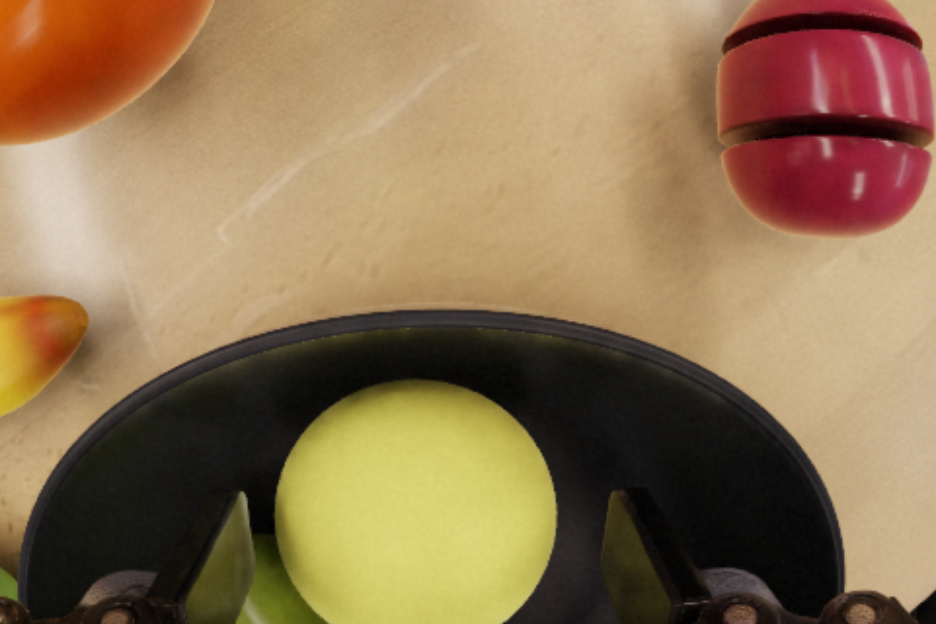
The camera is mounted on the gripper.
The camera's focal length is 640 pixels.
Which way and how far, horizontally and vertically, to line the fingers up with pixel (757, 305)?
8.8 centimeters to the right, then 3.5 centimeters up

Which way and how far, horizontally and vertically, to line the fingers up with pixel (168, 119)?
6.3 centimeters to the left, then 8.2 centimeters up

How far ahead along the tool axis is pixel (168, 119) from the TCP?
3.6 centimeters

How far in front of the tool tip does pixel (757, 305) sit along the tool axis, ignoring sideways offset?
3.4 centimeters

